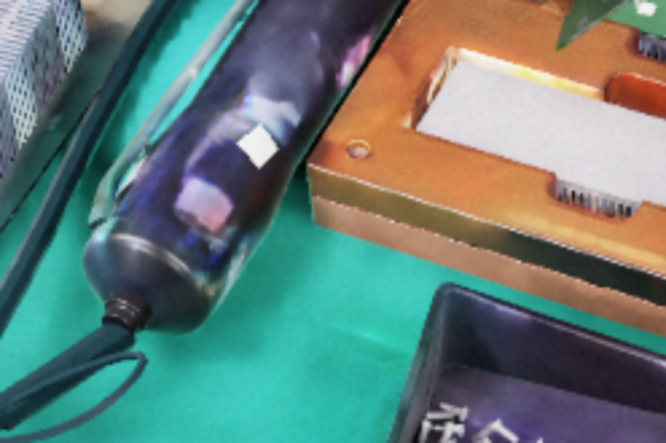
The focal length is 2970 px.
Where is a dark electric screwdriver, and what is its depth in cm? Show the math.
Location: (277, 84)
Edge pixels: (178, 75), (303, 156)
Apparent span = √((303 - 178)² + (156 - 75)²) = 149 px
Real span ≈ 5.9 cm
Depth = focal length · real span / apparent span = 2970 · 5.9 / 149 = 117.6 cm
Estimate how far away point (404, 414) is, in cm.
107.4
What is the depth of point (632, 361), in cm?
108.7
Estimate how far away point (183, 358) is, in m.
1.15
